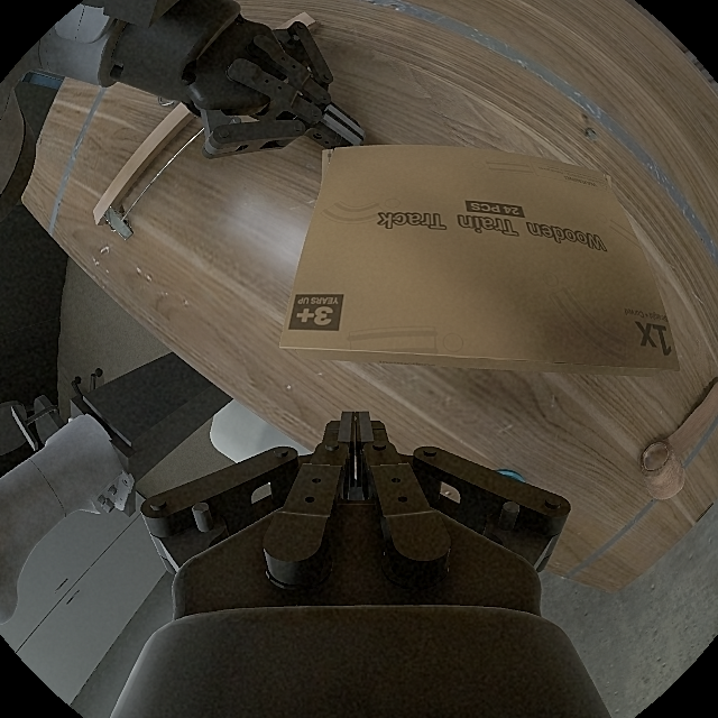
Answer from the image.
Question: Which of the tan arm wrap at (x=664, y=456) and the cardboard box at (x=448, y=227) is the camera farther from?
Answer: the tan arm wrap

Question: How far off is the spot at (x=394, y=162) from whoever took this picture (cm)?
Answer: 15.9 cm

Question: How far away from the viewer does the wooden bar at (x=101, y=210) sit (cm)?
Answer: 27.0 cm

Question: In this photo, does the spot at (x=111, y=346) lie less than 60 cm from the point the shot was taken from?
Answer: no

